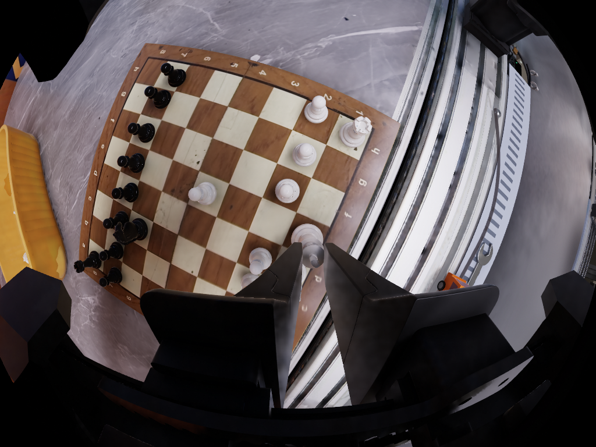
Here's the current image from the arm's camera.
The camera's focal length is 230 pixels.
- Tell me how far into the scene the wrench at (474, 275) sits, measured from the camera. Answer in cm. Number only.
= 17.4
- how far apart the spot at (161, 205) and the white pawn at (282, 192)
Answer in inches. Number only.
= 3.9
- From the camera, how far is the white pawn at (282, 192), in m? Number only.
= 0.128
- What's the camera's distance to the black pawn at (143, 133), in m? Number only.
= 0.133
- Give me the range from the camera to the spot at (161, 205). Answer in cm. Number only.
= 15.1
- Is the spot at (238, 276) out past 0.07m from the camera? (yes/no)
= Yes
